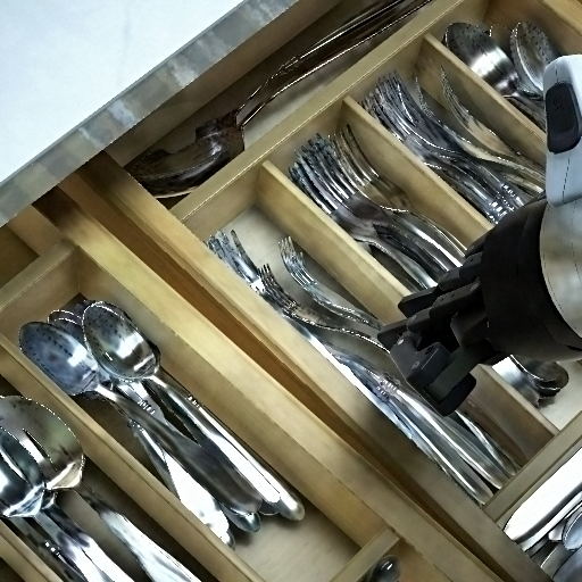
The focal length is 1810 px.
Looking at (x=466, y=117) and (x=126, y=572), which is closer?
(x=126, y=572)

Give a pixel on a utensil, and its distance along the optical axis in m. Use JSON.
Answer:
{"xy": [202, 467], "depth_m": 0.925}

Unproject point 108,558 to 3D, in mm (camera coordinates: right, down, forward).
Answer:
(-91, 133, 898)

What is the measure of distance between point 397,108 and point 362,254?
11.1cm

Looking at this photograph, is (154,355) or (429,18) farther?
(429,18)

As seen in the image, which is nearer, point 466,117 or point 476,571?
point 476,571

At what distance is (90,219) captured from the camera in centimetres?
96.0

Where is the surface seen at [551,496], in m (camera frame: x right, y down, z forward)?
(0.136, 0.107, 0.942)

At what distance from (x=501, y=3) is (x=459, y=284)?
27.0 cm

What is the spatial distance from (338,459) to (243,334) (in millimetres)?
89

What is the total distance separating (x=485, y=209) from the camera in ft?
3.320

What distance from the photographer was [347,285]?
1012 millimetres

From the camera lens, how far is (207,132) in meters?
1.054

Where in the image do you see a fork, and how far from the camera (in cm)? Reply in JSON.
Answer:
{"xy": [289, 306], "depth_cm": 98.1}

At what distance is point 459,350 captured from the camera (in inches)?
32.61

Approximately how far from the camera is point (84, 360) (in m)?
0.954

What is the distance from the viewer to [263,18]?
0.895m

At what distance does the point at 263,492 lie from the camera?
3.026 feet

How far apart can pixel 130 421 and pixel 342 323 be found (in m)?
0.142
